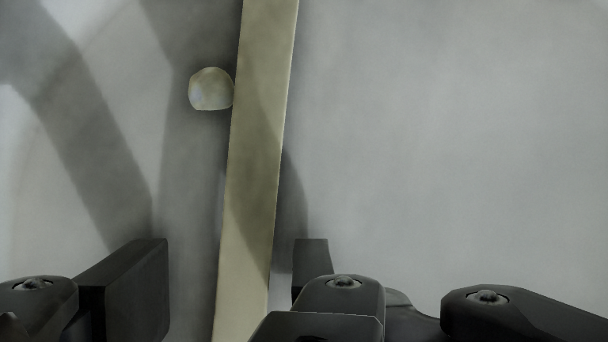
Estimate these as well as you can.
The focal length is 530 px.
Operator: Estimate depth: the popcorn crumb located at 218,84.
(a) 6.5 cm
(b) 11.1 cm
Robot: b
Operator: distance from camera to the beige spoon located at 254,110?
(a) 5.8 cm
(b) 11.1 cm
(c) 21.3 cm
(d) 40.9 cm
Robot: b
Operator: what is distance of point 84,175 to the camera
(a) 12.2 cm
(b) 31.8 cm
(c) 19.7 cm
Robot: a
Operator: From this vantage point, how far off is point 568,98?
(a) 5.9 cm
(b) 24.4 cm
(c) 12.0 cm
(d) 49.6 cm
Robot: c
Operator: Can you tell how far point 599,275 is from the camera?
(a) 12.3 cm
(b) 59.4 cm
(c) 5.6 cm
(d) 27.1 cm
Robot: a
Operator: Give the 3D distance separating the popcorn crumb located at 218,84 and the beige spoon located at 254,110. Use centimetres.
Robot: 0.9 cm.
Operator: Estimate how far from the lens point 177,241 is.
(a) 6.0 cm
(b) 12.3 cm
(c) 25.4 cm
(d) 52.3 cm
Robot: b
